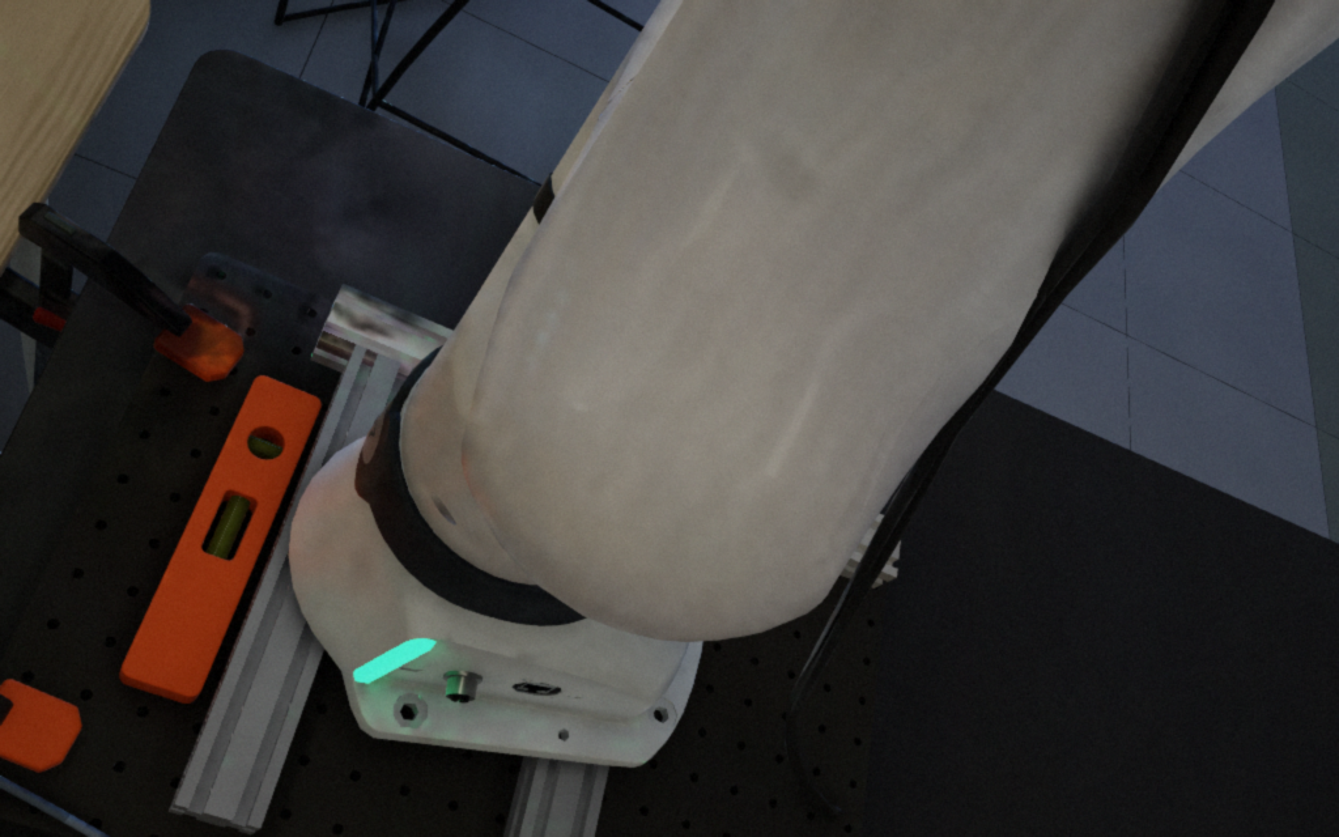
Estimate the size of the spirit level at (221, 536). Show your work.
Real size ≈ 16.6 cm
Edges: (154, 694), (287, 384)
Size in the image = sqrt((287 - 154)^2 + (694 - 384)^2) = 337 px
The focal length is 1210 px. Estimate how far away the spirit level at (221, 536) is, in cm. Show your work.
Distance from the camera = focal length * real size / size in the image = 1210 * 16.6 / 337 = 59.6 cm
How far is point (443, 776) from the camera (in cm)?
60.1
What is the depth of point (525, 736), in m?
0.587
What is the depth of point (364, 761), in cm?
58.6
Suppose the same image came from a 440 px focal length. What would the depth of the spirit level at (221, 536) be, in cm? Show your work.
Distance from the camera = focal length * real size / size in the image = 440 * 16.6 / 337 = 21.7 cm
